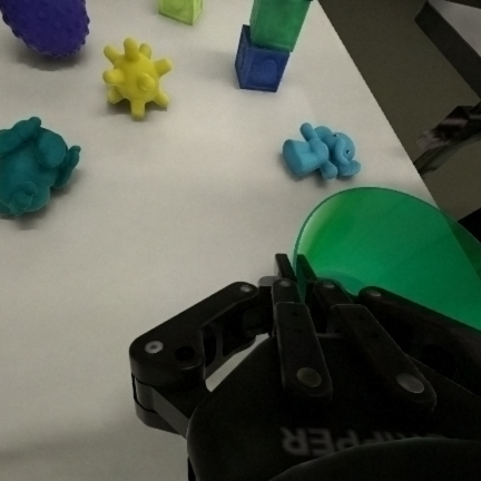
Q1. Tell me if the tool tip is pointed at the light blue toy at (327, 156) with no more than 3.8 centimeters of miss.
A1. Nope

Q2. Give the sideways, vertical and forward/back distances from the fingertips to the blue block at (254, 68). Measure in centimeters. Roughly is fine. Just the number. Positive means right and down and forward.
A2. [-1, -16, 25]

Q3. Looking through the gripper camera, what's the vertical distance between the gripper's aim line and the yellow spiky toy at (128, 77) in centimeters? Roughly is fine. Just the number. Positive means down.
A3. -13

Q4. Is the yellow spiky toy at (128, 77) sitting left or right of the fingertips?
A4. left

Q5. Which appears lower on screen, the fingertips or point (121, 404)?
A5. Point (121, 404)

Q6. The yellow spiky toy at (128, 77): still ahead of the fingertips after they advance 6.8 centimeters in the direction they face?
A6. Yep

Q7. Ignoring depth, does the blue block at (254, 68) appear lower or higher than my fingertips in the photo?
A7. Higher

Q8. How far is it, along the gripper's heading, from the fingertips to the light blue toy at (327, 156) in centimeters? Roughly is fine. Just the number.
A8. 18

